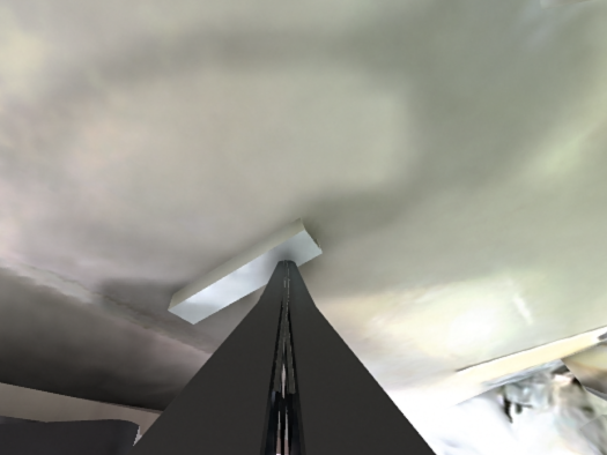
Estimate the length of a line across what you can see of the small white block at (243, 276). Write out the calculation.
True span ≈ 1.9 cm
Endpoints: (232, 258), (252, 291)
Apparent span = √((252 - 232)² + (291 - 258)²) = 39 px
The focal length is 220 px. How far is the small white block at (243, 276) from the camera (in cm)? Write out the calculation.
Distance = focal length · true span / apparent span = 220 · 1.9 / 39 = 10.7 cm
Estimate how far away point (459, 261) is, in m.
0.13
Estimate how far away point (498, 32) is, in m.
0.07
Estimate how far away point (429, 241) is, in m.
0.12
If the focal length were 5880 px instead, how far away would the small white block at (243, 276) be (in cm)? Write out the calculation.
Distance = focal length · true span / apparent span = 5880 · 1.9 / 39 = 286.5 cm
